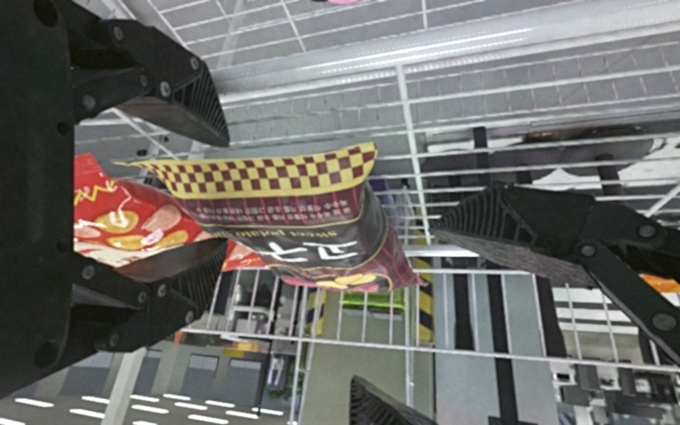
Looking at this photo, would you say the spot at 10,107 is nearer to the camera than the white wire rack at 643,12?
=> Yes
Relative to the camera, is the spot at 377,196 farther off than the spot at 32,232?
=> Yes
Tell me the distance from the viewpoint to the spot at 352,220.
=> Approx. 17.1 cm
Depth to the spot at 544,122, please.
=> Approx. 135.2 cm
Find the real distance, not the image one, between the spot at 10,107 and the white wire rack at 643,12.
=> Approx. 18.0 cm
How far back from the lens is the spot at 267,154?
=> Approx. 175.4 cm
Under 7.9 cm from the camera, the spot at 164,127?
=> No
